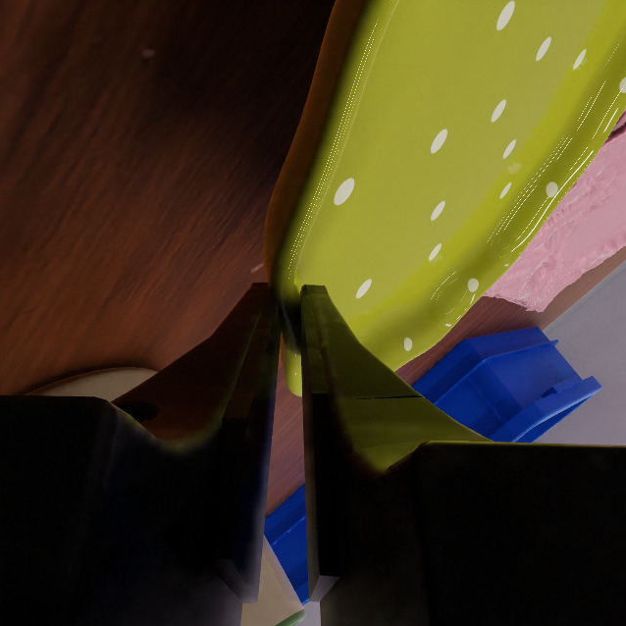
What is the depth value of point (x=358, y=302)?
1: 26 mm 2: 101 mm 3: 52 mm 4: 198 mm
4: 198 mm
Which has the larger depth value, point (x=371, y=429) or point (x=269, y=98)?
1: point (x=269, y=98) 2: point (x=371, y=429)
1: point (x=269, y=98)
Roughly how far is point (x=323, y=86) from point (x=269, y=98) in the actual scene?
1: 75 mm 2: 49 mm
1: 75 mm
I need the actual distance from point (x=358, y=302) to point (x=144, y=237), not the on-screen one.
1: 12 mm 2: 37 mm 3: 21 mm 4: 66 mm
4: 66 mm
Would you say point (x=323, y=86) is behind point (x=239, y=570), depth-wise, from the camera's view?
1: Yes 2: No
1: Yes
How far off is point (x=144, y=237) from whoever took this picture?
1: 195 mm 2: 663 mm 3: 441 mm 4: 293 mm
1: 195 mm
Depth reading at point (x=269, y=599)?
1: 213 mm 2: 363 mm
1: 213 mm
